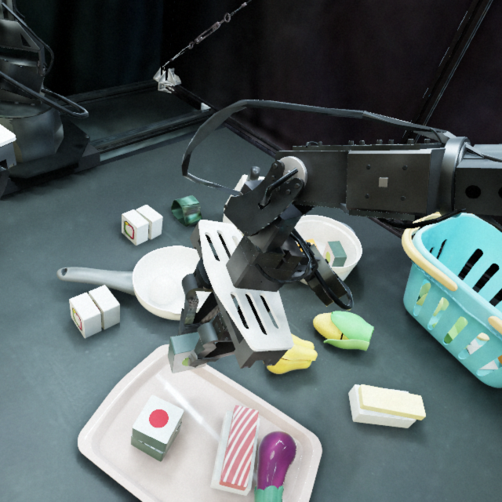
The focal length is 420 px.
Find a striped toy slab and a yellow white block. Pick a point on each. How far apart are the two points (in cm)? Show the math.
Striped toy slab: at (231, 471), depth ≈ 38.8 cm
Yellow white block: at (378, 396), depth ≈ 48.4 cm
Offset in the image plane ≈ 17.0 cm
Depth offset = 48.4 - 38.8 = 9.6 cm
Distance = sqrt(offset in the image plane^2 + depth offset^2) = sqrt(17.0^2 + 9.6^2) = 19.5 cm
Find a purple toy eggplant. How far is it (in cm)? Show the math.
Pixel: (274, 460)
Edges: (257, 465), (288, 468)
Size in pixels = sqrt((288 - 257)^2 + (468 - 465)^2) = 31 px
Real size ≈ 3.0 cm
Distance = focal length * real size / size in pixels = 420 * 3.0 / 31 = 40.6 cm
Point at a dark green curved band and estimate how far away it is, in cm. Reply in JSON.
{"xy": [186, 208], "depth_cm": 66.2}
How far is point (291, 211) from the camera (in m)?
0.33
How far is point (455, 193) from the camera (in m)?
0.23
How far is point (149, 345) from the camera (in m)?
0.51
